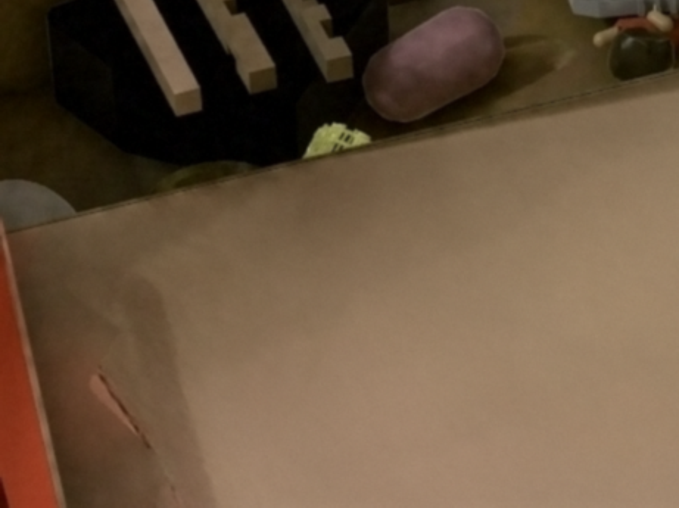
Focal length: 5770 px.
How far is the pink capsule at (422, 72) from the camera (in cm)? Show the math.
Real size ≈ 5.1 cm
Opposite edges: (369, 104), (497, 27)
Size in the image = √((497 − 369)² + (104 − 27)²) = 149 px
Distance from the camera = focal length × real size ÷ size in the image = 5770 × 5.1 ÷ 149 = 197.5 cm
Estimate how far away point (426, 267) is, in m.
1.727
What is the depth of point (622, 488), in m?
1.689
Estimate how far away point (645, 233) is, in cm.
174.4
